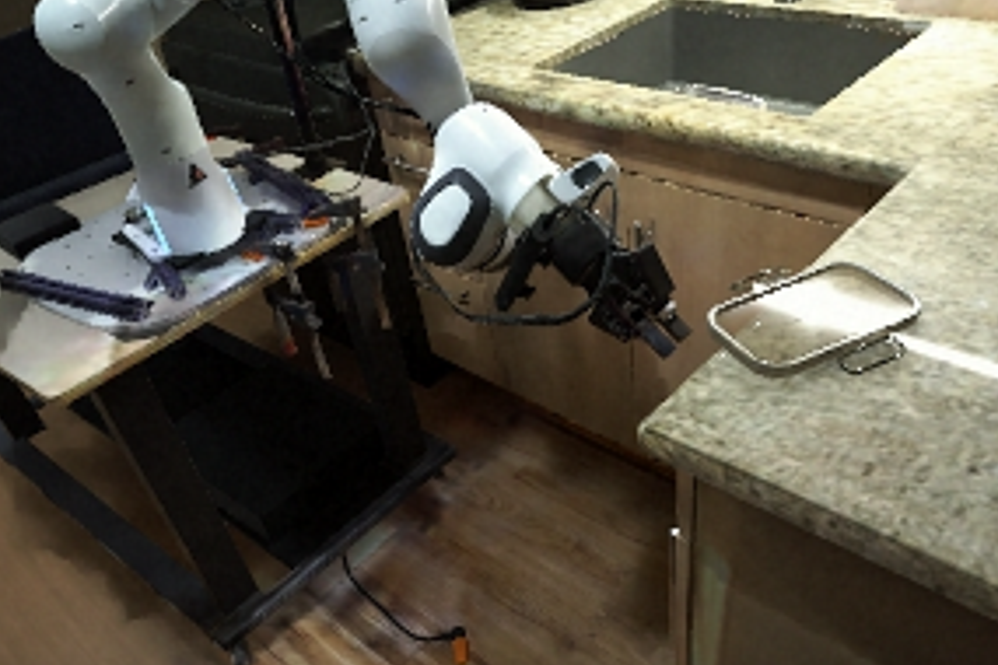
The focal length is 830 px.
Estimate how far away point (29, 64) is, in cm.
147.5
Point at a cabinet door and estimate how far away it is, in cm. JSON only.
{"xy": [684, 614], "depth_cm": 93.1}
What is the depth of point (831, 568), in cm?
72.9
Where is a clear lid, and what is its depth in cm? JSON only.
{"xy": [789, 348], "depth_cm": 77.6}
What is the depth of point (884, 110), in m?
1.151
